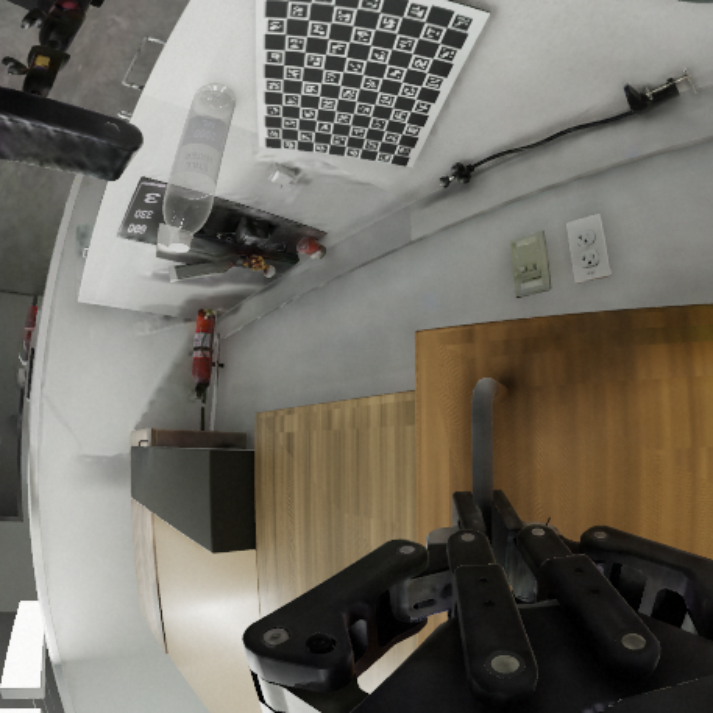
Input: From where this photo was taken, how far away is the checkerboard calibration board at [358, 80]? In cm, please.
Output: 57.8cm
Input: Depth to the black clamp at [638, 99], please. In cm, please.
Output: 50.5cm
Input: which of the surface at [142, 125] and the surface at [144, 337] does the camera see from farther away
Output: the surface at [144, 337]
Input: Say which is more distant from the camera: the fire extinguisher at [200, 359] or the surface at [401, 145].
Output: the fire extinguisher at [200, 359]
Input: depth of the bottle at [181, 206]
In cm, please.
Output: 53.2cm
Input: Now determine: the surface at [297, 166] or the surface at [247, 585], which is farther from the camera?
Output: the surface at [297, 166]
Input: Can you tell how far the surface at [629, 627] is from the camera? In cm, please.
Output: 5.9cm
